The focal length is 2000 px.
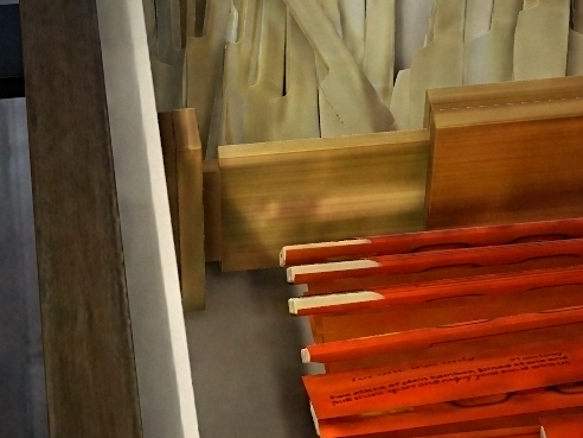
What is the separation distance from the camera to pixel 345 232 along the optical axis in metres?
0.56

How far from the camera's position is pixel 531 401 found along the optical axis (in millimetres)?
519

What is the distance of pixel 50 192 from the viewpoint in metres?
0.46

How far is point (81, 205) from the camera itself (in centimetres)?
45.6

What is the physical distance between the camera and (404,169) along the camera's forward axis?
54.9 centimetres

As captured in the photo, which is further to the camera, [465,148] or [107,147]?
[465,148]

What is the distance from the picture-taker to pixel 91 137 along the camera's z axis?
471 millimetres

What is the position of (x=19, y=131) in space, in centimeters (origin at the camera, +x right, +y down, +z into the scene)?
(-22.4, -7.2, 164.5)

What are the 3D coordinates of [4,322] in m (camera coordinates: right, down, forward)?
(-0.217, 0.078, 1.503)

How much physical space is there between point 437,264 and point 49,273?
0.438 feet

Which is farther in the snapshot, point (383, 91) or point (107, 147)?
point (383, 91)

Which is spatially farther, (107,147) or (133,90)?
(133,90)

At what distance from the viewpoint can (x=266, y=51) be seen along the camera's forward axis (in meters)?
0.63

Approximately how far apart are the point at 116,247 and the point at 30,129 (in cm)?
4.4

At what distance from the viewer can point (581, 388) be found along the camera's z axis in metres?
0.52

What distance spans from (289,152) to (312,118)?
0.249 feet

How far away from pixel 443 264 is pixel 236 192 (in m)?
0.06
